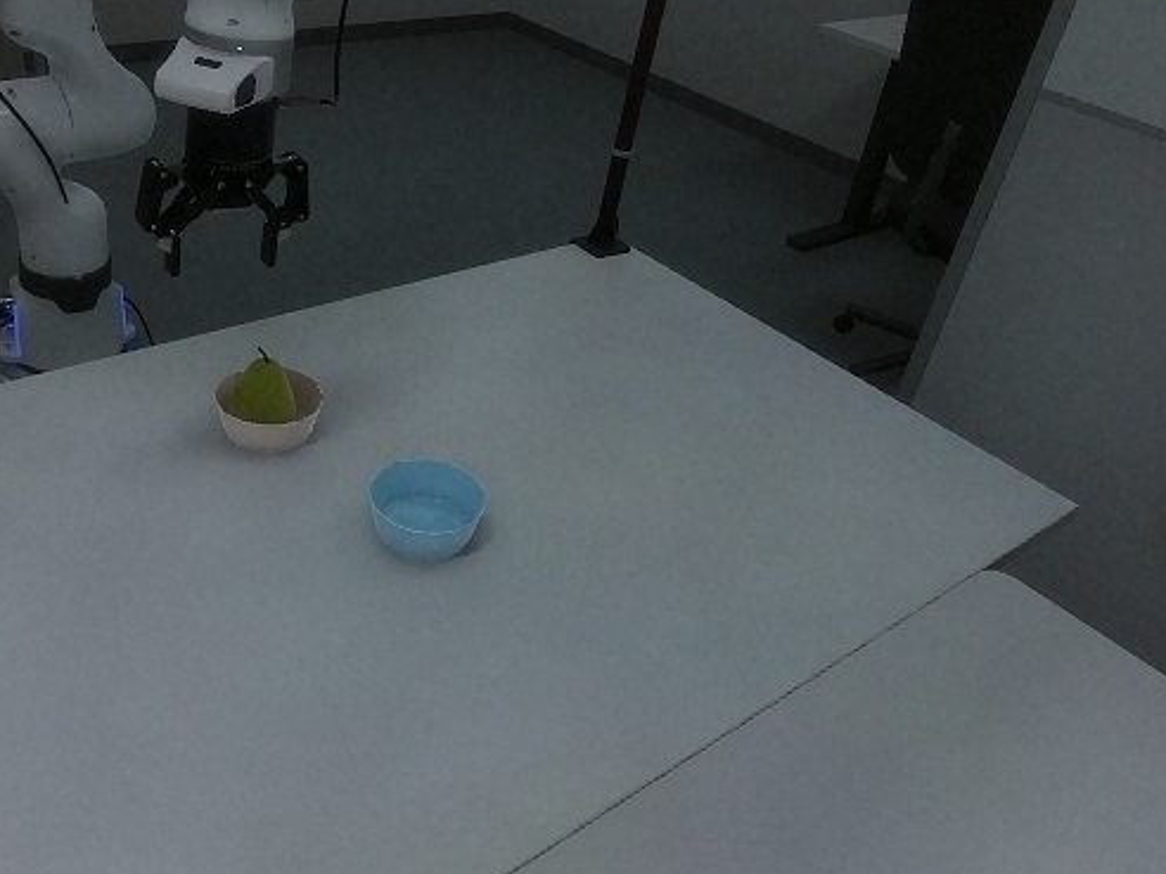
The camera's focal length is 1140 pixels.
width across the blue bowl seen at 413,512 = 0.1 meters
